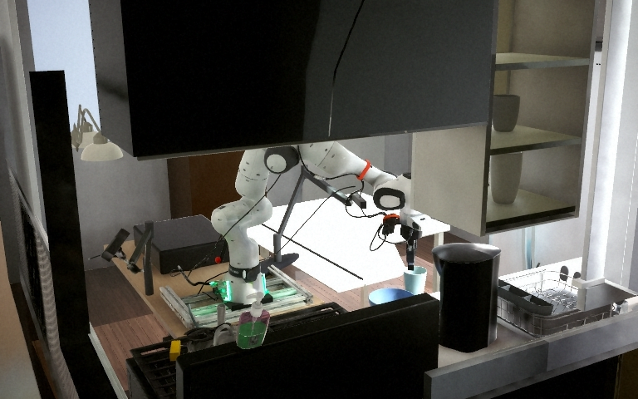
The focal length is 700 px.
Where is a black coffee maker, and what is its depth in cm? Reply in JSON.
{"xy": [463, 295], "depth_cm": 220.5}
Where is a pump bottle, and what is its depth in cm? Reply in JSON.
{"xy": [247, 327], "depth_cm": 165.8}
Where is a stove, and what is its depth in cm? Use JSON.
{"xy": [141, 358], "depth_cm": 216.6}
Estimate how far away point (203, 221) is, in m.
3.451
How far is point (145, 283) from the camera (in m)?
2.836
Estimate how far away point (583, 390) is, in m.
2.305
